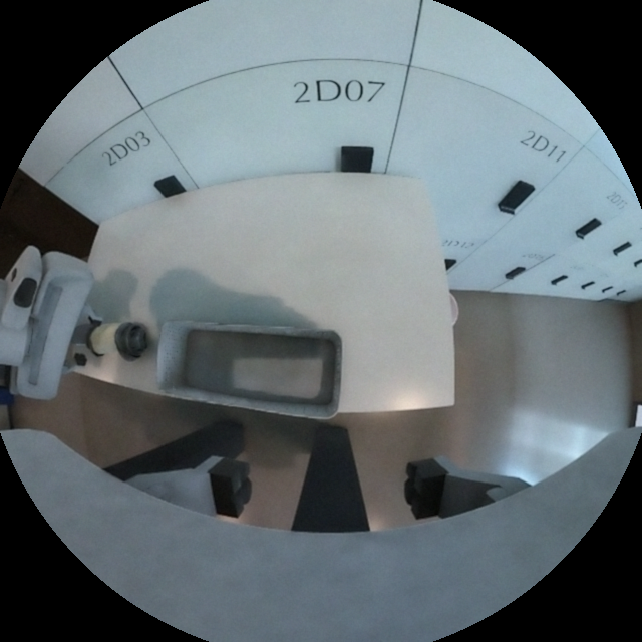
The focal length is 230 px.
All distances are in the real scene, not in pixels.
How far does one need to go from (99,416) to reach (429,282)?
6.691 ft

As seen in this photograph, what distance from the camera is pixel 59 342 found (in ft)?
0.506

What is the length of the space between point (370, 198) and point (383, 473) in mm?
1139

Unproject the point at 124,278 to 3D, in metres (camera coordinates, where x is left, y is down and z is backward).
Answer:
(0.399, -0.087, -0.354)

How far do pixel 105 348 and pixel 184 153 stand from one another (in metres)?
0.368

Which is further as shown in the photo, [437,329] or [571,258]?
[571,258]

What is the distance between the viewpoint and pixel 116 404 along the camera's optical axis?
3.467 feet

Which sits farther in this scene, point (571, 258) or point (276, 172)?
point (571, 258)

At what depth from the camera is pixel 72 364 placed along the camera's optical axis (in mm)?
191

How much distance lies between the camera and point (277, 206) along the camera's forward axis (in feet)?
1.172

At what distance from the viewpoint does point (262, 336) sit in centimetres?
31.6

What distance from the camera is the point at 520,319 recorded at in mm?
1035

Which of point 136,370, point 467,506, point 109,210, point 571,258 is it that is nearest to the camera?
point 467,506

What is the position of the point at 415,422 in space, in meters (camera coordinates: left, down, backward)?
(-0.451, 0.485, -0.981)

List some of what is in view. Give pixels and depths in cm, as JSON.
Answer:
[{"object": "container", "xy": [274, 376], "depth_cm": 30.5}, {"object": "shovel", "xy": [131, 338], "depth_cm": 28.8}]

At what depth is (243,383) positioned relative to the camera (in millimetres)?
305

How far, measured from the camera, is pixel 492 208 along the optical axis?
41.9cm

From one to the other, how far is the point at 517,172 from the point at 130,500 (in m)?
0.605
